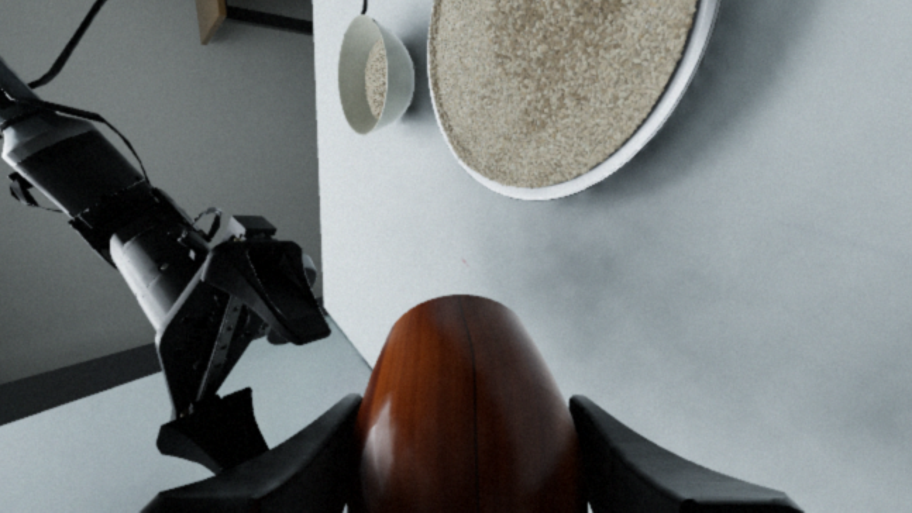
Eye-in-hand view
Is the rice @ 554,79 to your left, gripper-wise? Return a boolean. False
Work out how far the rice @ 554,79 is from the camera's viewpoint. (Unit: centimeters) Digits only. 22.9
which way in the cam pic up or down so the jaws face the rice @ 554,79 up
